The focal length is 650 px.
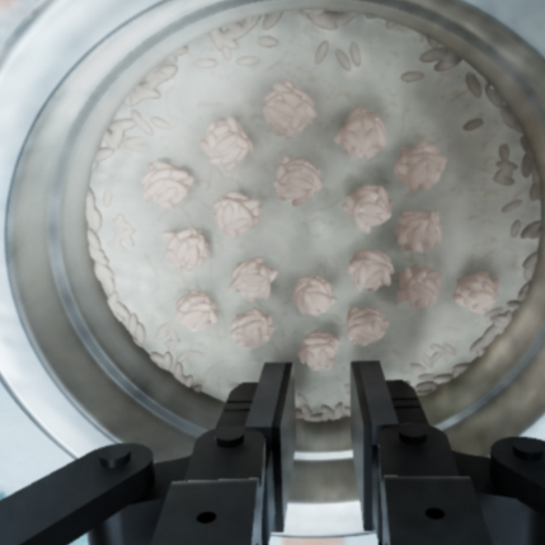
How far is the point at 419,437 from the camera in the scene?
10.9cm

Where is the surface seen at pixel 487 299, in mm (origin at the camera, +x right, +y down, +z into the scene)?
(48, 6, 143)

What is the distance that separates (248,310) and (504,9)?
8.5cm

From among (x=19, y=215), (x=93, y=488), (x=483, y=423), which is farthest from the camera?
(x=483, y=423)

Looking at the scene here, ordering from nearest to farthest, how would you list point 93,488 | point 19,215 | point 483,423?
1. point 93,488
2. point 19,215
3. point 483,423

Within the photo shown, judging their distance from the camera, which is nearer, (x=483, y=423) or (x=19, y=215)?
(x=19, y=215)

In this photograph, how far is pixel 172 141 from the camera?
0.136 m

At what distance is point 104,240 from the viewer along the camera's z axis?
0.148m

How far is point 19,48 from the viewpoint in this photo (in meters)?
0.105

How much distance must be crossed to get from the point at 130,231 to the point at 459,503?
92mm

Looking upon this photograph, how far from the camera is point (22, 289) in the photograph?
0.132m

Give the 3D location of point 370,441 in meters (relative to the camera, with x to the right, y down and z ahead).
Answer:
(0.018, 0.031, 0.120)

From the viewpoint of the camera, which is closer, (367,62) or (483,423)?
(367,62)

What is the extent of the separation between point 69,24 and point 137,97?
2.7 centimetres

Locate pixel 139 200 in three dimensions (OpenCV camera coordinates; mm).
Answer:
(-28, -16, 143)

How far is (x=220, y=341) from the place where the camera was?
0.524ft

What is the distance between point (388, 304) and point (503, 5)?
0.239 ft

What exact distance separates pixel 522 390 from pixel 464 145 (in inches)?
2.26

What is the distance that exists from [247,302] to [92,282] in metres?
0.035

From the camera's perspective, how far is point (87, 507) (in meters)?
0.097

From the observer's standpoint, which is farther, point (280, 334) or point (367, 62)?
point (280, 334)

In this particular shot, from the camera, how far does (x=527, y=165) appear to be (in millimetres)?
132

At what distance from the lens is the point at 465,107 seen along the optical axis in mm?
128
